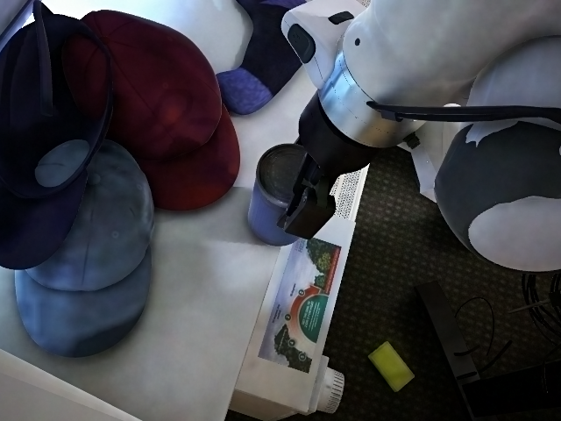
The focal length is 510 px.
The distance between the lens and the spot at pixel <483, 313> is 145.7 cm.
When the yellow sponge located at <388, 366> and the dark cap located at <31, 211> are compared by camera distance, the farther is the yellow sponge.
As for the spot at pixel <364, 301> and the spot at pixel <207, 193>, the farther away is the spot at pixel <364, 301>.
